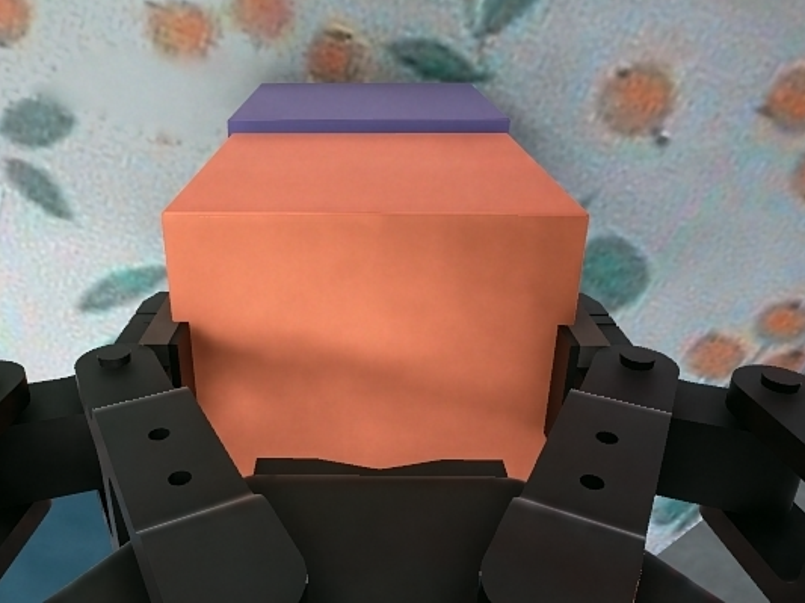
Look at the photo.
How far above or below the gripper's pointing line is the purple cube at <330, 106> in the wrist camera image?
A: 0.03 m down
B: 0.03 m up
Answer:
B
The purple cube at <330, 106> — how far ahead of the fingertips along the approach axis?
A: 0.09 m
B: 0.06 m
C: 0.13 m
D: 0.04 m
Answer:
B
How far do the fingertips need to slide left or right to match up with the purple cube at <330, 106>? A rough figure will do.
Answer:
0.01 m left
